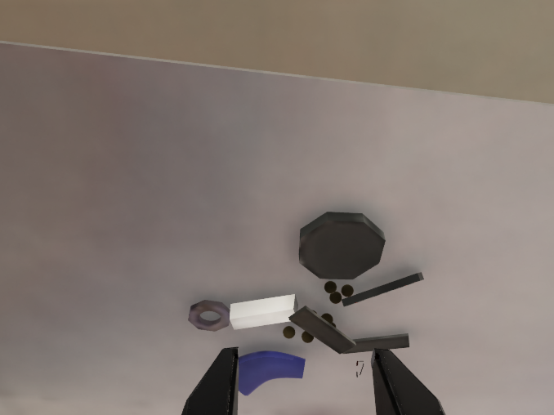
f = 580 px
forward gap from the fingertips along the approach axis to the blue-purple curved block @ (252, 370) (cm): 2.2
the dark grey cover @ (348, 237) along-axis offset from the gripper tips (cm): 2.6
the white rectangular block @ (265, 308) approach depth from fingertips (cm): 2.6
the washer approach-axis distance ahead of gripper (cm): 2.8
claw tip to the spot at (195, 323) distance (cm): 4.7
